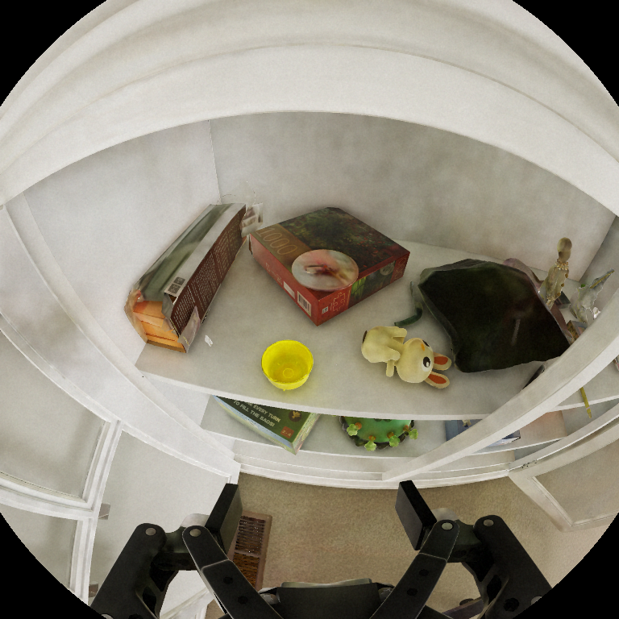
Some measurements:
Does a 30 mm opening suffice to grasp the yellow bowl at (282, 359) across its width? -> nope
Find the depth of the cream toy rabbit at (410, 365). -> 277 mm
